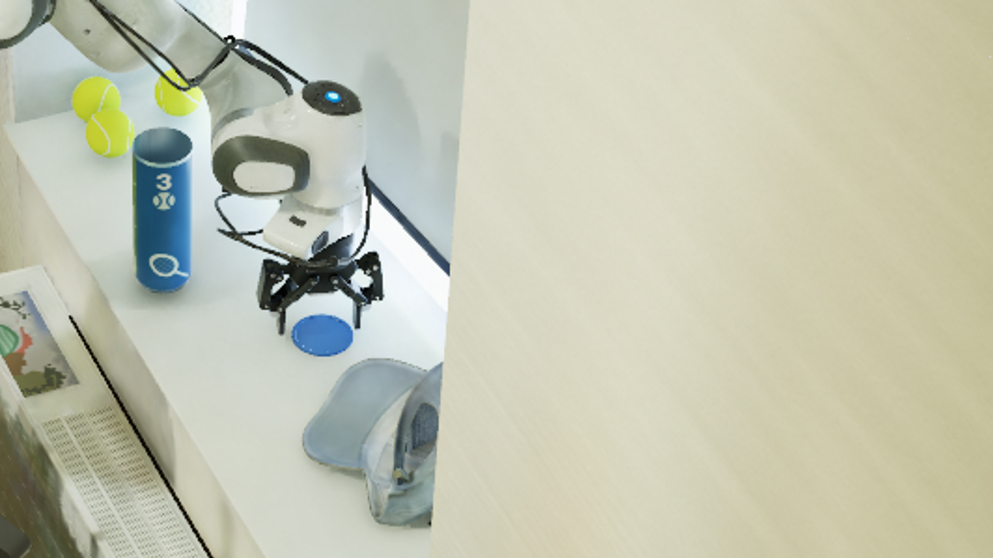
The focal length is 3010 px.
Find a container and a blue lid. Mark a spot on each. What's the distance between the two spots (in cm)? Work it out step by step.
Container: pixel (161, 180), depth ≈ 360.0 cm
Blue lid: pixel (312, 329), depth ≈ 368.4 cm
Difference across the image ≈ 25.1 cm
Depth difference = 368.4 − 360.0 = 8.4 cm
Distance = √(difference across the image² + depth difference²) = √(25.1² + 8.4²) = 26.5 cm
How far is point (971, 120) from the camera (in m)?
1.835
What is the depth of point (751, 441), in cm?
223.0
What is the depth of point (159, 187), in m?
3.608
